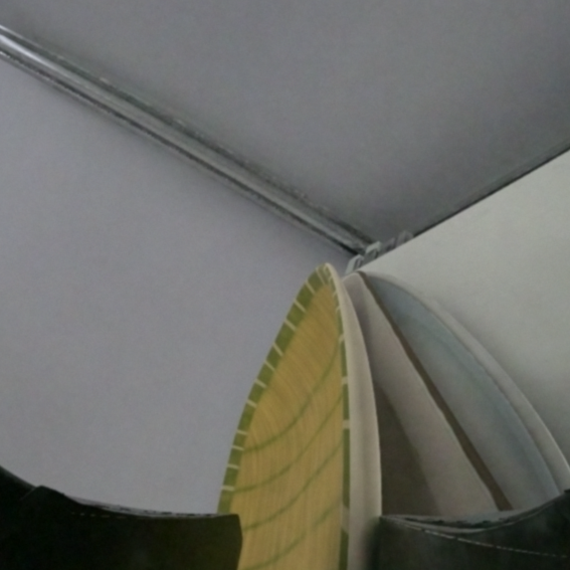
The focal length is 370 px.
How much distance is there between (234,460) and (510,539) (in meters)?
0.237

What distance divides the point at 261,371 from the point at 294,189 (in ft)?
0.693

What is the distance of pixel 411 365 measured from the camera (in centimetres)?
12.3

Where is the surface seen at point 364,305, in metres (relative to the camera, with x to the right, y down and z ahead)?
(0.046, 0.012, 0.211)

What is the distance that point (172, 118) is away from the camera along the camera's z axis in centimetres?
34.9

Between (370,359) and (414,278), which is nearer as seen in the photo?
(370,359)

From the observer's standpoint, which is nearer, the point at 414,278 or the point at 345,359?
the point at 345,359

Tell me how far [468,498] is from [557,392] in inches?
2.10

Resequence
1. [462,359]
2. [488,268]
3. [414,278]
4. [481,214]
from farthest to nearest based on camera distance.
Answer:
1. [414,278]
2. [481,214]
3. [488,268]
4. [462,359]

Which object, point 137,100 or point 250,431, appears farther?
point 137,100

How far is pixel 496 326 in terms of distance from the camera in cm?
14.6

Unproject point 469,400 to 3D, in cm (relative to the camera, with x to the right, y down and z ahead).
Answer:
(7.2, 4.7, 12.7)

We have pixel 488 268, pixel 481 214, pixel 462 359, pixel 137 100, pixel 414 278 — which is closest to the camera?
pixel 462 359

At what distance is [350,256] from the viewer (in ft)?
1.376

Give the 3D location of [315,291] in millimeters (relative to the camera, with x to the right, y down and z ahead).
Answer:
(17, 3, 209)

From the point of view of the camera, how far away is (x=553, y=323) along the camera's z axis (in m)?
0.116

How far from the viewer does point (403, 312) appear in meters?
0.192

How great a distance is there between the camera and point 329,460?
148 millimetres

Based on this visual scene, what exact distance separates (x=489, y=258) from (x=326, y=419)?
0.120 meters

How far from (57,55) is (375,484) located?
0.482 meters

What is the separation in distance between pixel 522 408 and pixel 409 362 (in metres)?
0.050

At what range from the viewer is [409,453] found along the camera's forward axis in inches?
5.38

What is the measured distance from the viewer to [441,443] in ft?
0.337
